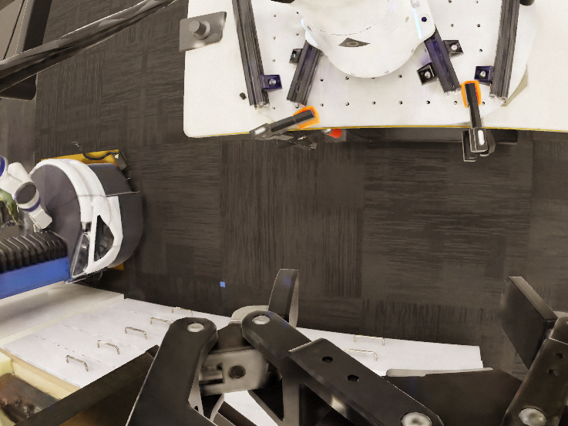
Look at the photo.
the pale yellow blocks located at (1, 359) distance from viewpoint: 1.1 m
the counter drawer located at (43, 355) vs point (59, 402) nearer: Point (59, 402)
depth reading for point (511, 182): 1.2 m
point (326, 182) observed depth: 1.5 m
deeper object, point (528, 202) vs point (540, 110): Point (528, 202)
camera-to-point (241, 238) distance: 1.7 m
